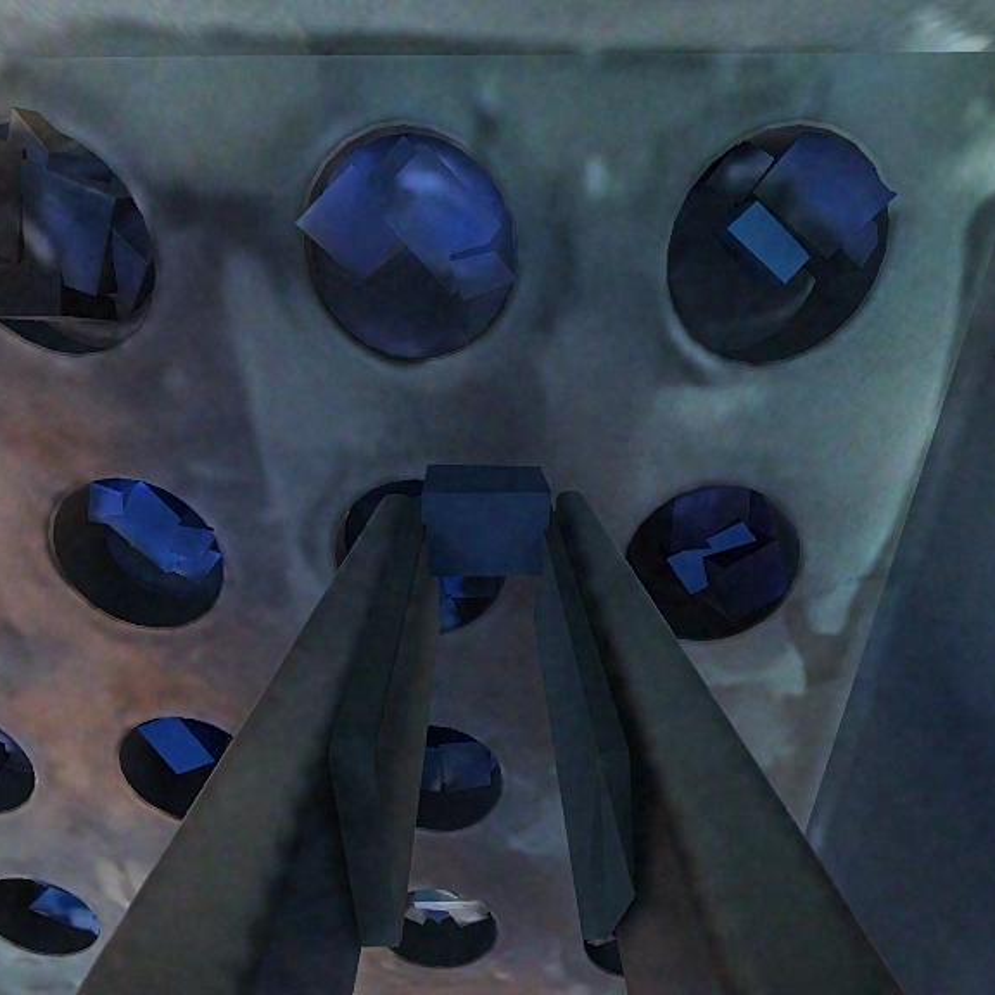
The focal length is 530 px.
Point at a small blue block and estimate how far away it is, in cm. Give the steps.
Position in the image: (512, 505)
Endpoints: (421, 520), (548, 520)
Size in pixels = 548 − 421 = 127 px
Actual size ≈ 1.6 cm
Depth = focal length × actual size / size in pixels = 530 × 1.6 / 127 = 6.7 cm
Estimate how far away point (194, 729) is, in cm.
12.7
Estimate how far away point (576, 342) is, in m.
0.09
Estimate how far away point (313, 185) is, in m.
0.08
